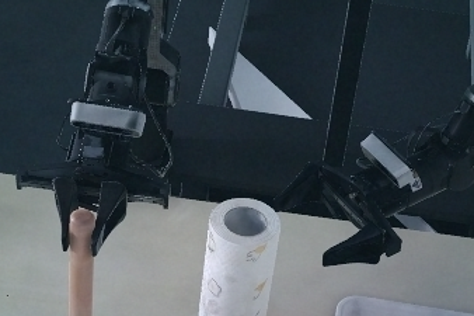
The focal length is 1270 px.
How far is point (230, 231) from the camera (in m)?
1.427
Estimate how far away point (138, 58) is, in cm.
142.9
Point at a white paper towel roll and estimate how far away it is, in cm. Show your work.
Location: (223, 315)
Opposite edges: (202, 288), (268, 296)
Size in pixels = sqrt((268 - 202)^2 + (296 - 288)^2) = 66 px
Real size ≈ 7.9 cm
Depth = focal length * real size / size in pixels = 1270 * 7.9 / 66 = 152.0 cm
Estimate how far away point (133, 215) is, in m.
1.805
